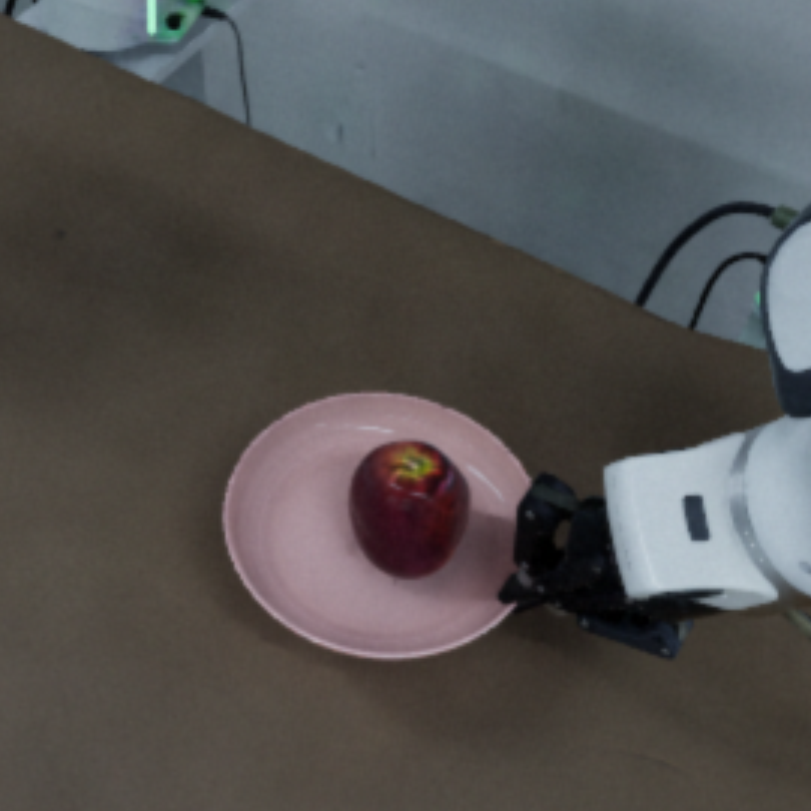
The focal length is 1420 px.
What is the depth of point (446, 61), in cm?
189.5
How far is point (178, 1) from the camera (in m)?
1.48
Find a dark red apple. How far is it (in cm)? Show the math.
Pixel: (400, 515)
Edges: (410, 439), (410, 578)
Apparent size = 578 - 439 = 139 px
Actual size ~ 8.4 cm
Distance from the camera = focal length * actual size / apparent size = 1420 * 8.4 / 139 = 85.8 cm
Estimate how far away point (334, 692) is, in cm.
89.4
